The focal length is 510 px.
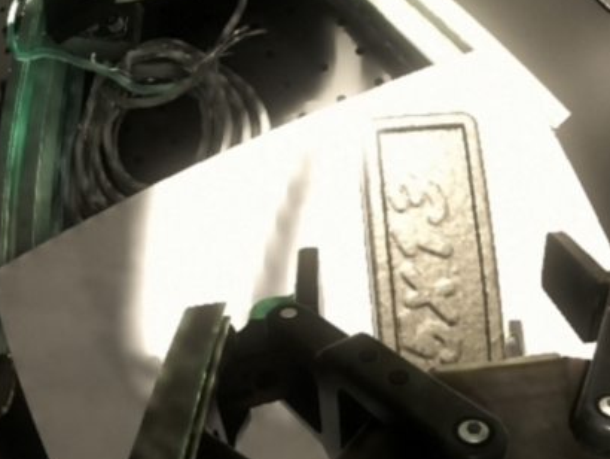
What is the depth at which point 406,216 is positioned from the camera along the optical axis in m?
0.201

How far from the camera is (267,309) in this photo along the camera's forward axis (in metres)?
0.132

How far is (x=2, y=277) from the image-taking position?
0.243 meters

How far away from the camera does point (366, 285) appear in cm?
22.4

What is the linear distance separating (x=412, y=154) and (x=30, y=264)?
0.199 m

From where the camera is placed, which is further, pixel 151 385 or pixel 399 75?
pixel 399 75

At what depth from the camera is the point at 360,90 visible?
0.973ft

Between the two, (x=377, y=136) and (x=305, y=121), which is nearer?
(x=377, y=136)

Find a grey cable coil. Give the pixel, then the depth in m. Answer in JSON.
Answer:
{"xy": [225, 100], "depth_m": 0.271}

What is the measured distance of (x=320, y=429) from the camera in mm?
112

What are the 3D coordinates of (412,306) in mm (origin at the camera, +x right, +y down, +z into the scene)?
(42, 30, 194)

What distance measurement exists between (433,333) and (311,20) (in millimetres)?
218

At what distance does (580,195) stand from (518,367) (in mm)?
161

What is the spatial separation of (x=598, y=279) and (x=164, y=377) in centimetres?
11.3

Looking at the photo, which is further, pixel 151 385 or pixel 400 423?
pixel 151 385

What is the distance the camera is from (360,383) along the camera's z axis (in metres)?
0.089

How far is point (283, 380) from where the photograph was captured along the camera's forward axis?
0.119 meters

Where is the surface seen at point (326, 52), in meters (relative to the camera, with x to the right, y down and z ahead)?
(0.012, -0.110, 0.305)
